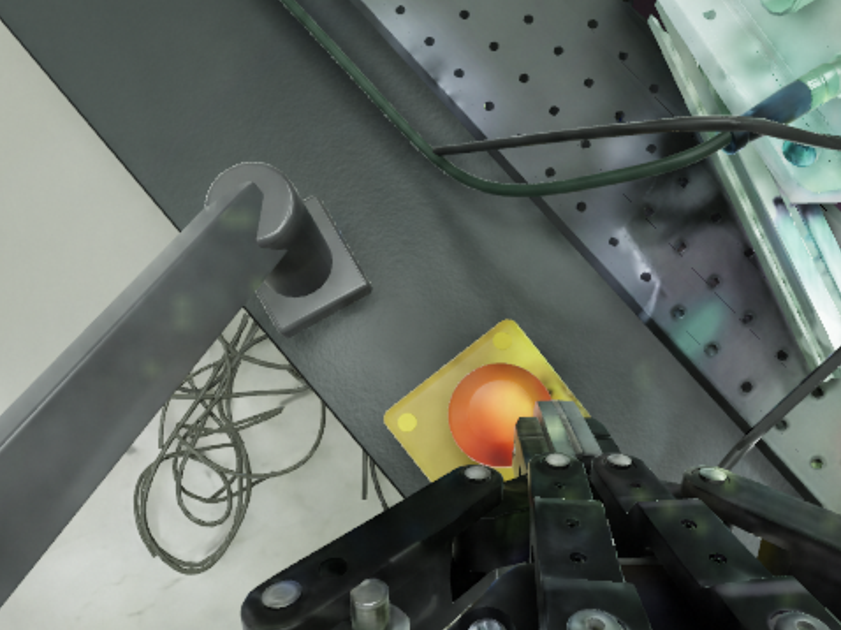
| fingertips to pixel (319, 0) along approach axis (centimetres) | 24 |
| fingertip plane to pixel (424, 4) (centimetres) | 22 |
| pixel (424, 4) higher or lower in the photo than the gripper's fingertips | higher |
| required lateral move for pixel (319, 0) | left |
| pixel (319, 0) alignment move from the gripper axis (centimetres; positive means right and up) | [-11, 17] |
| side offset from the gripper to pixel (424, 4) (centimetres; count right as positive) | -4 |
